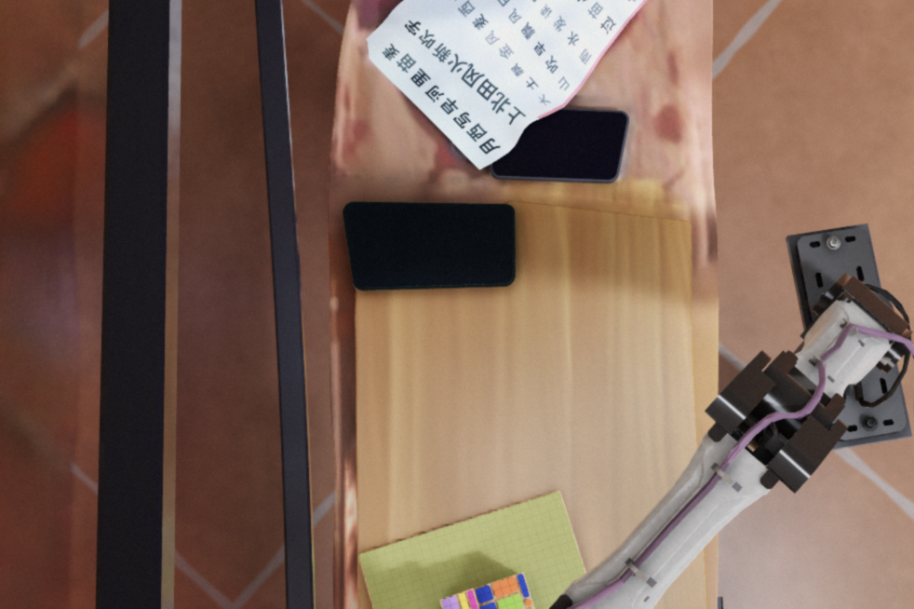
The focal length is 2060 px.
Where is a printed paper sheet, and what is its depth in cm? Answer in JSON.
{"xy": [518, 10], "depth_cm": 204.8}
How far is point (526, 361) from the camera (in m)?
1.95
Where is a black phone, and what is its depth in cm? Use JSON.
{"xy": [399, 260], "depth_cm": 195.6}
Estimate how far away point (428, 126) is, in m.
2.02
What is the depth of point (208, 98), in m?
2.50
